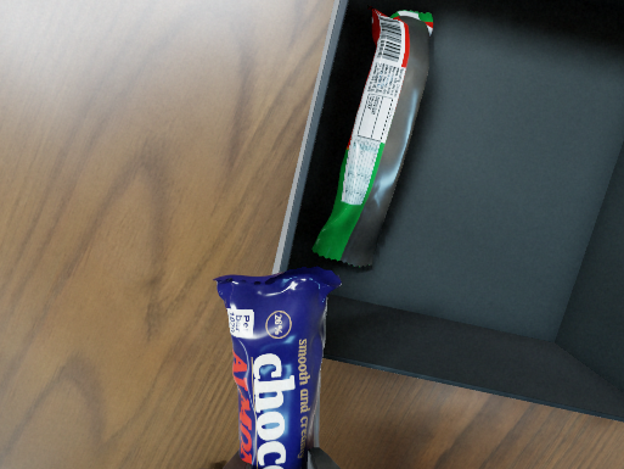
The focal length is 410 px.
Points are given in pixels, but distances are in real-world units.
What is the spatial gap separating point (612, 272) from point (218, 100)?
23.3 centimetres

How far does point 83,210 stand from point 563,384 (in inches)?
10.52

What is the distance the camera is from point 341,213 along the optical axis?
0.702ft

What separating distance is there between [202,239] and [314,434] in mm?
134

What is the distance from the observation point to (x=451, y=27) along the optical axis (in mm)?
224

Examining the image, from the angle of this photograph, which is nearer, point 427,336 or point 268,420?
point 268,420

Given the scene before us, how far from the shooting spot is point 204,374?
0.849 feet

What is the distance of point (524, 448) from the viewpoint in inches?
11.12

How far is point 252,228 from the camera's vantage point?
0.242 metres

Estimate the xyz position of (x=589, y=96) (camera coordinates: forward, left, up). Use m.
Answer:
(0.236, -0.152, 0.076)

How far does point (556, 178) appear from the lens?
24.4 centimetres

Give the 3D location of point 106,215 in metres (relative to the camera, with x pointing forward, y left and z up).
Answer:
(0.235, 0.121, 0.012)

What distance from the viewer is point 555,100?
9.26 inches

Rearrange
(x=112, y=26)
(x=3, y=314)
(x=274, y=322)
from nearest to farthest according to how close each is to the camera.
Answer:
(x=274, y=322) → (x=112, y=26) → (x=3, y=314)

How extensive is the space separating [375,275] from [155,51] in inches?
7.04

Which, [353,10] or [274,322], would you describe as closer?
[274,322]

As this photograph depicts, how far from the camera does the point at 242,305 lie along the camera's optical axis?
0.122 metres

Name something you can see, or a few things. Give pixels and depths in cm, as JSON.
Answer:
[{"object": "slim snack bar", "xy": [355, 217], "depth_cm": 21.7}, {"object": "dark blue chocolate bar", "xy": [268, 372], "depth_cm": 12.2}]
